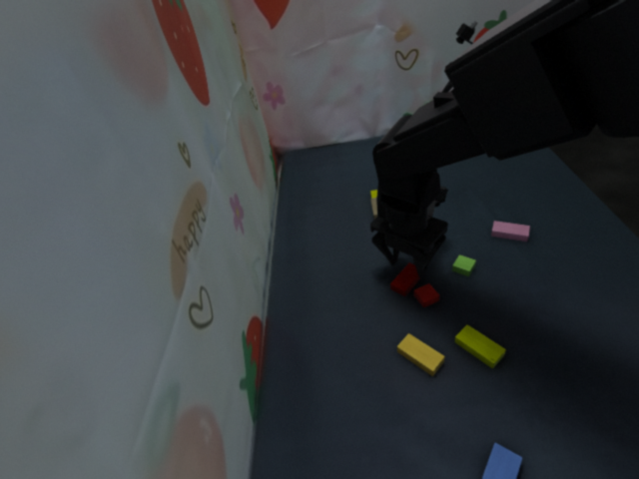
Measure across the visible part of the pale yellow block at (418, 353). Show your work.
Actual size ≈ 6.2 cm
Edge pixels: (401, 341), (439, 367)
Size in the image = √((439 - 401)² + (367 - 341)²) = 46 px
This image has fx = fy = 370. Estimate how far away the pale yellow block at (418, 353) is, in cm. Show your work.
Depth = focal length · actual size / size in the image = 370 · 6.2 / 46 = 49.9 cm
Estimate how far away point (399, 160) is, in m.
0.44
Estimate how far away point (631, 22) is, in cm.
21.2
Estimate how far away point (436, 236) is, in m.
0.54
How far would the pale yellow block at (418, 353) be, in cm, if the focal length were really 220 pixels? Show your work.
Depth = focal length · actual size / size in the image = 220 · 6.2 / 46 = 29.7 cm
